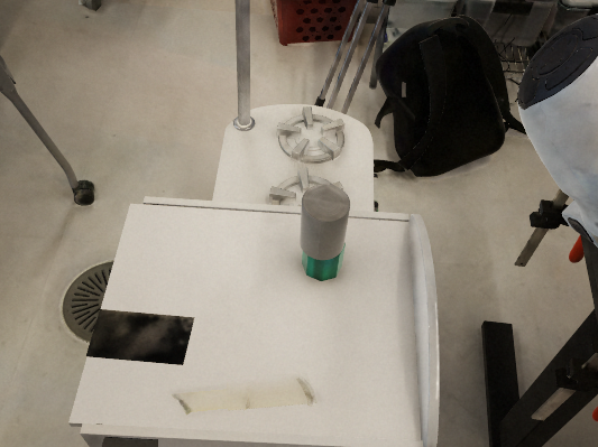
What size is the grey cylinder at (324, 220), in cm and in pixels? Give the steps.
Real size ≈ 7.3 cm
Edge pixels: (322, 259), (326, 183)
Apparent size = √((326 − 322)² + (259 − 183)²) = 76 px
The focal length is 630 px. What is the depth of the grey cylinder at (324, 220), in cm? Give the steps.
Depth = focal length × real size ÷ apparent size = 630 × 7.3 ÷ 76 = 60.5 cm
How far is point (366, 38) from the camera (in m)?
2.217
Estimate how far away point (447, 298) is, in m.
1.594
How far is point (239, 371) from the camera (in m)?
0.565
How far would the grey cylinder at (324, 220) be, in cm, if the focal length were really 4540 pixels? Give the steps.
Depth = focal length × real size ÷ apparent size = 4540 × 7.3 ÷ 76 = 436.1 cm
